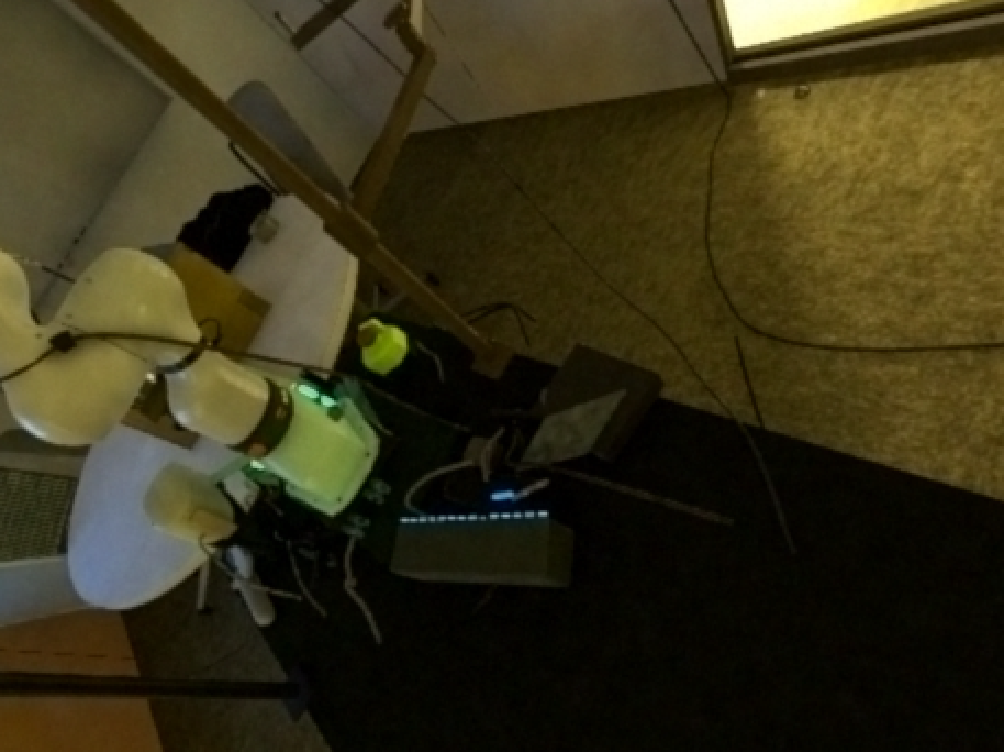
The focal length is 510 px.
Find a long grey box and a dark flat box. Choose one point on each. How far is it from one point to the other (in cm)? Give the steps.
Long grey box: pixel (438, 542), depth ≈ 63.3 cm
Dark flat box: pixel (600, 410), depth ≈ 60.9 cm
Offset in the image plane ≈ 25.6 cm
Depth offset = 63.3 - 60.9 = 2.4 cm
Total distance = sqrt(offset in the image plane^2 + depth offset^2) = sqrt(25.6^2 + 2.4^2) = 25.7 cm
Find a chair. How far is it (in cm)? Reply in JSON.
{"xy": [5, 596], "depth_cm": 157.7}
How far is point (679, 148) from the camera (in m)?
1.771
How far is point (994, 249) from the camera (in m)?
1.112
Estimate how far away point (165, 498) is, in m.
0.757
